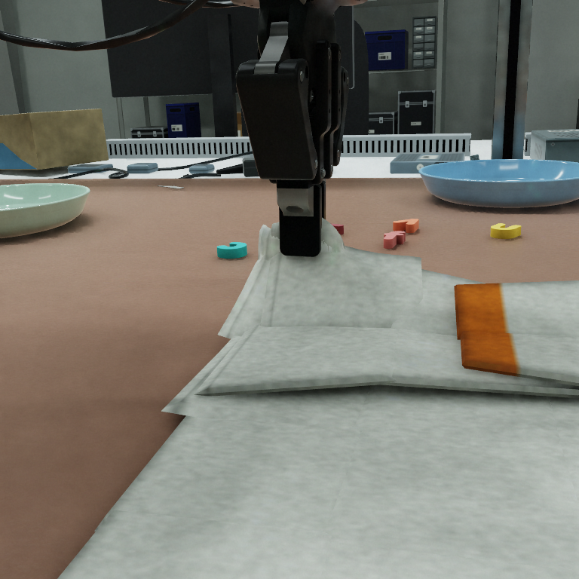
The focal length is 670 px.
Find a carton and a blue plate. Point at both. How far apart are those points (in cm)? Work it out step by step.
Carton: pixel (24, 149), depth: about 121.5 cm
Blue plate: pixel (561, 185), depth: about 67.6 cm
Gap in the image plane: about 77.1 cm
Depth gap = 121.5 - 67.6 = 53.9 cm
Straight-line distance = sqrt(gap in the image plane^2 + depth gap^2) = sqrt(77.1^2 + 53.9^2) = 94.1 cm
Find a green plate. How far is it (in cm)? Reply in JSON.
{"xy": [16, 212], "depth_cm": 63.3}
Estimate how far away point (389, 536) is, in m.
0.20
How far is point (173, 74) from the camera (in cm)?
157.9
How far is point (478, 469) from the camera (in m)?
0.23
